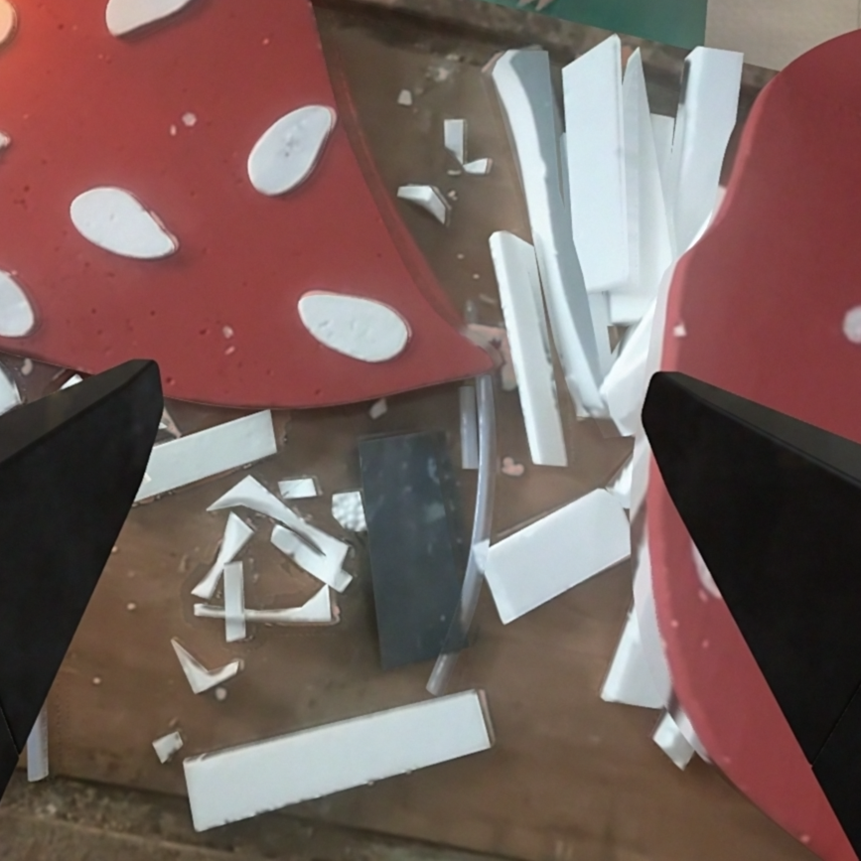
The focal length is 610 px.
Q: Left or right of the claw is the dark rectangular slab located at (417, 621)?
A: right
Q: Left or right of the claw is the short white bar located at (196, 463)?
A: left
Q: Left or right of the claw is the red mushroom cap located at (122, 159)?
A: left
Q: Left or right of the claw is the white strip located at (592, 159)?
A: right
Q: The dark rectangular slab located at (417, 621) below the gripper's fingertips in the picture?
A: yes
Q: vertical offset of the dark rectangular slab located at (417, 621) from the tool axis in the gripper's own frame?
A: 0.207 m down
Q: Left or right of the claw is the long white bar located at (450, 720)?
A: right
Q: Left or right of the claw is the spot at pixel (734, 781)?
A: right
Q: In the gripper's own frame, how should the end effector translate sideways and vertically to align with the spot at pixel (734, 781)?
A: 0.143 m right, then 0.211 m down
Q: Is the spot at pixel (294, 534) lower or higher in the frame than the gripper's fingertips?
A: lower
